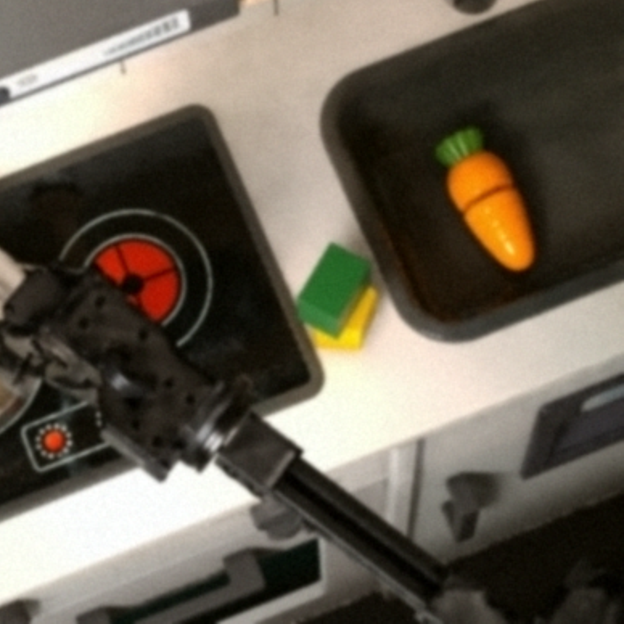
The physical width of the carrot comes out to 0.03 metres.
The segment joining the carrot at (481, 185) and the green block at (328, 295) has a length of 0.17 metres.
A ruler laid along the carrot would read about 0.09 metres.
